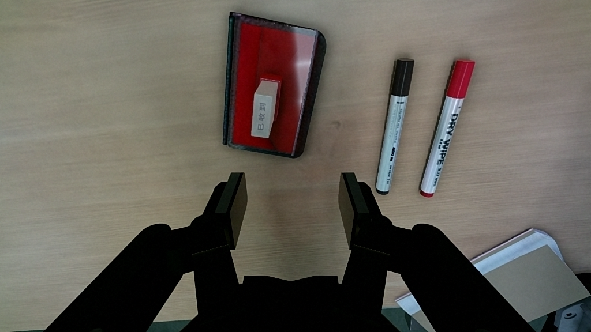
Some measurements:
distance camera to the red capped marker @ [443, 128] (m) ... 0.280
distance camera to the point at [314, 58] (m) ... 0.253
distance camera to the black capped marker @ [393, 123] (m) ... 0.276
